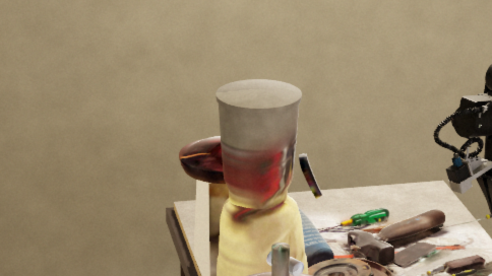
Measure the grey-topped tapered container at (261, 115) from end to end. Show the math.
True span ≈ 21.1 cm
Opposite edges: (258, 79), (258, 209)
Span in pixels = 209 - 79 = 130 px
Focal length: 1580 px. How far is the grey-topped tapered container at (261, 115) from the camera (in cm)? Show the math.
Depth = focal length × true span / span in pixels = 1580 × 21.1 / 130 = 256.4 cm
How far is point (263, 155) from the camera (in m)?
2.520
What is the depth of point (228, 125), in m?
2.527
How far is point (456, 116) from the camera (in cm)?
278.1
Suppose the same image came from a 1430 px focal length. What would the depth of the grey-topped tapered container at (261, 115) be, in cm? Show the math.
Depth = focal length × true span / span in pixels = 1430 × 21.1 / 130 = 232.1 cm
